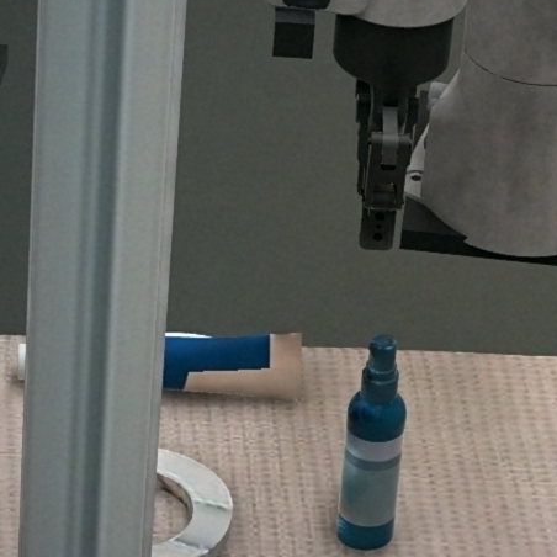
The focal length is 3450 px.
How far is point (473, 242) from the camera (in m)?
2.57
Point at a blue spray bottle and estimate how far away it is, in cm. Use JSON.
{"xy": [355, 514], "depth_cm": 225.9}
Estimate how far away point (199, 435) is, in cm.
236.4
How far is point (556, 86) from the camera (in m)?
2.51
